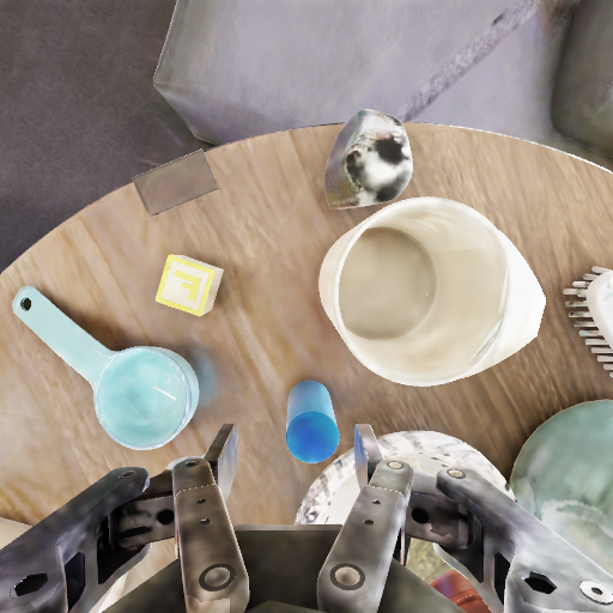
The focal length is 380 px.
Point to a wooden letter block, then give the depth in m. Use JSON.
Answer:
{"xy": [193, 279], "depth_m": 0.227}

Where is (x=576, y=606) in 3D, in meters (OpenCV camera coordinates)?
(0.051, 0.057, 0.073)

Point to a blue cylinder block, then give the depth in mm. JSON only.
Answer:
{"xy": [316, 423], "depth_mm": 208}

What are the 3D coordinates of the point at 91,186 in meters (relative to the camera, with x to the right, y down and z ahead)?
(-0.692, -0.387, 1.236)

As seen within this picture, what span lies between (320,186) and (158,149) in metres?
1.169

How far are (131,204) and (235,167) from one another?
2.87 inches

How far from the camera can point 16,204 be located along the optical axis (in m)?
1.235

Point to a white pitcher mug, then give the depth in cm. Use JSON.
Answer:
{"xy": [408, 261], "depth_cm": 25.3}

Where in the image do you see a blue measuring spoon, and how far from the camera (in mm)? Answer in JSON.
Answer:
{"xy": [144, 414], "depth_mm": 257}

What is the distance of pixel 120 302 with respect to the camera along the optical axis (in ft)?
0.849

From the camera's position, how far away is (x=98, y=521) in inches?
4.11

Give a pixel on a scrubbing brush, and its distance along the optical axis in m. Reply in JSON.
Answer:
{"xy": [601, 309], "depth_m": 0.241}

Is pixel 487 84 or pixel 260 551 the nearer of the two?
pixel 260 551

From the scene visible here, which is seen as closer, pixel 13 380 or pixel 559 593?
pixel 559 593

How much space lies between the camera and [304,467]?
10.77 inches

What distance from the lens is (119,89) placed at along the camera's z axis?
1.211 metres

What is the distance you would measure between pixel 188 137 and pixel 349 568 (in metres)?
1.353

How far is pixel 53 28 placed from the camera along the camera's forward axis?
1.189 metres

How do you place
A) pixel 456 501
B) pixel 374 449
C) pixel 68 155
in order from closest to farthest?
pixel 456 501
pixel 374 449
pixel 68 155

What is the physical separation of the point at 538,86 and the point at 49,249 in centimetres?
105.4

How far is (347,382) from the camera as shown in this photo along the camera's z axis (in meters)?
0.268

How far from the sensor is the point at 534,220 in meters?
0.260
